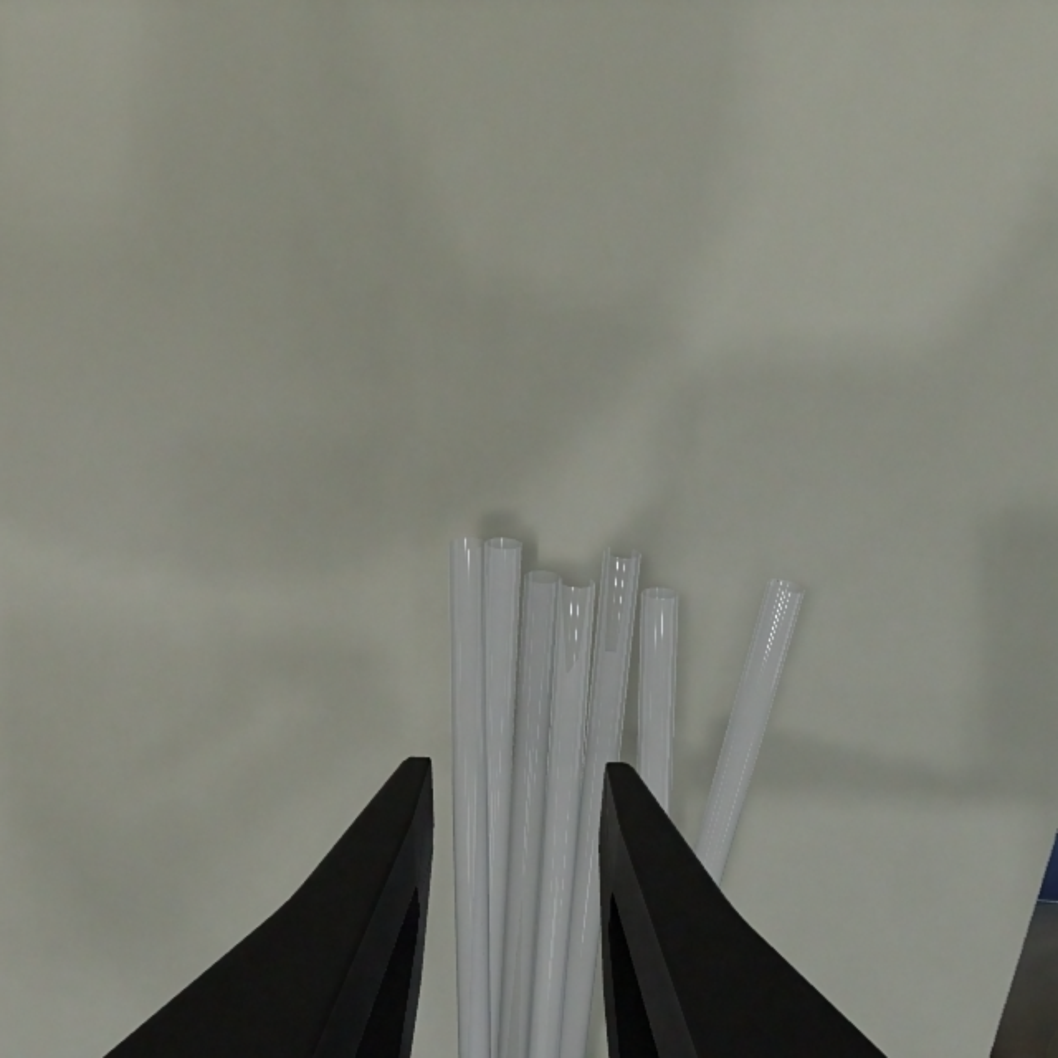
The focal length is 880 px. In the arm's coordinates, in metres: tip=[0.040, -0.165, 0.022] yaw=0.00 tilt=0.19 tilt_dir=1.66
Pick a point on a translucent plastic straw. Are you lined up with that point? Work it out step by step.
Translucent plastic straw: pixel (531, 827)
Where the gripper would land: (524, 686)
Offset right in the image ≈ 0.002 m
Offset up in the image ≈ -0.026 m
Image right, in the arm's axes = (cos(yaw), sin(yaw)) = (cos(0.00), sin(0.00)) = (1.000, 0.000)
Image up, in the arm's axes = (-sin(yaw), cos(yaw)) = (0.000, 1.000)
Move = offset right · image right + offset up · image up = 0.002 · (1.000, 0.000) + (-0.026) · (0.000, 1.000) = (0.002, -0.026) m
Target = tip + move = (0.040, -0.165) + (0.002, -0.026) = (0.042, -0.191) m
Length of the move = √(0.002² + (-0.026)²) = 0.026 m
Lined up (within 0.02 m)? 0.026 ≥ 0.02, so no
